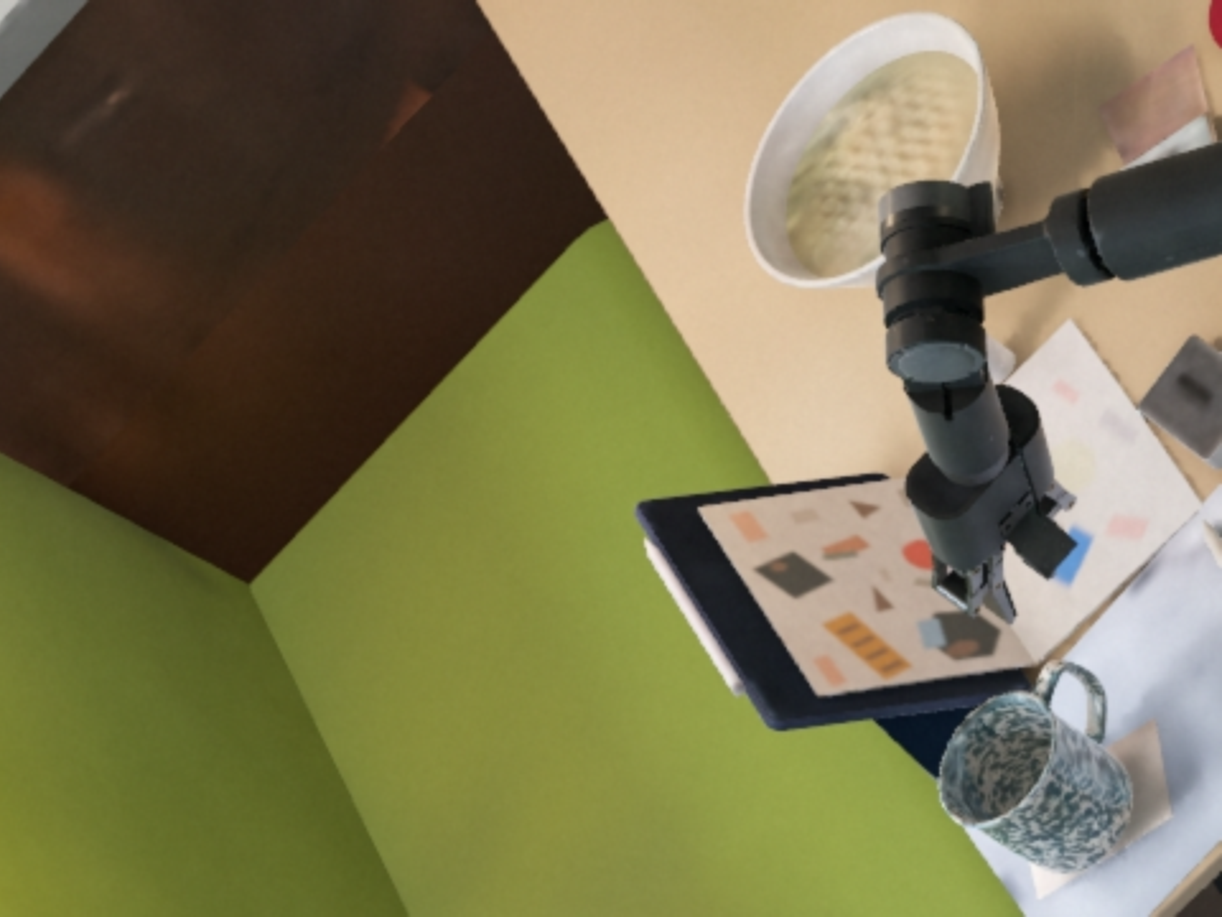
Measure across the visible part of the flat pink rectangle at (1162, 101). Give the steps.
Physical size ≈ 7.5 cm
Endpoints: (1110, 136), (1201, 76)
Apparent size = sqrt((1201 - 1110)^2 + (136 - 76)^2) = 109 px
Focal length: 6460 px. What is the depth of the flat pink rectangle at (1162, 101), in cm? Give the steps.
Depth = focal length * physical size / apparent size = 6460 * 7.5 / 109 = 444.5 cm
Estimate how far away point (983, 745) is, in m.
3.959
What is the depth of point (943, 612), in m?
4.102
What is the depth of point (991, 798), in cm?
396.7
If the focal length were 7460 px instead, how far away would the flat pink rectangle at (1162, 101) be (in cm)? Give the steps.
Depth = focal length * physical size / apparent size = 7460 * 7.5 / 109 = 513.3 cm
